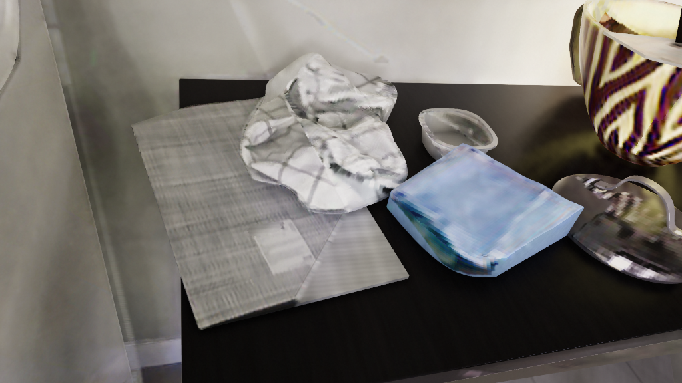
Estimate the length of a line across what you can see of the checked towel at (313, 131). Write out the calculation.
Real span ≈ 18.9 cm
Endpoints: (257, 109), (407, 168)
Apparent span = √((407 - 257)² + (168 - 109)²) = 161 px
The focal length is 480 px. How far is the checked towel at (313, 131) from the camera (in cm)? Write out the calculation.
Distance = focal length · real span / apparent span = 480 · 18.9 / 161 = 56.3 cm
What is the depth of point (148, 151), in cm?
52.7
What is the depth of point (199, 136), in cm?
56.1
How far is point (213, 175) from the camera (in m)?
0.51
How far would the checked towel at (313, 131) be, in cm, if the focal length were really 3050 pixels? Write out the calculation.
Distance = focal length · real span / apparent span = 3050 · 18.9 / 161 = 358.0 cm
